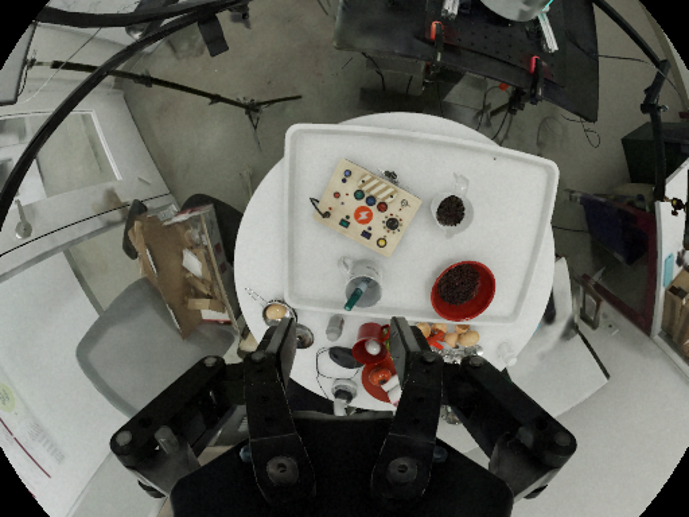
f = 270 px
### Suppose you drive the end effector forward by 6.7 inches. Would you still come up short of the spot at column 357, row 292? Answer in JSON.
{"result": true}

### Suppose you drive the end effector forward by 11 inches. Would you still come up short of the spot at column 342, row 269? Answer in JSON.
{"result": true}

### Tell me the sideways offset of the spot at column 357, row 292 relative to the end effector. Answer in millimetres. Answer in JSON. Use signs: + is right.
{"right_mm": 28}

